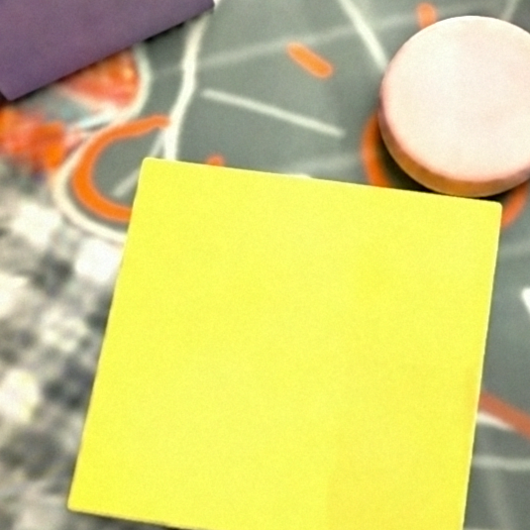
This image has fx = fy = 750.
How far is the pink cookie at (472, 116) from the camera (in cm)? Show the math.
Real span ≈ 4.6 cm
Endpoints: (472, 17), (472, 197)
Apparent span = 197 − 17 = 180 px
Depth = focal length × real span ÷ apparent span = 750 × 4.6 ÷ 180 = 19.2 cm
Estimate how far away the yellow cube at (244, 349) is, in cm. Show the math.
Real span ≈ 6.1 cm
Endpoints: (106, 327), (479, 388)
Apparent span = √((479 − 106)² + (388 − 327)²) = 378 px
Depth = focal length × real span ÷ apparent span = 750 × 6.1 ÷ 378 = 12.1 cm
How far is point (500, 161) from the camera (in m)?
0.178
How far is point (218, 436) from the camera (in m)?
0.119
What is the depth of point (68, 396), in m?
0.182
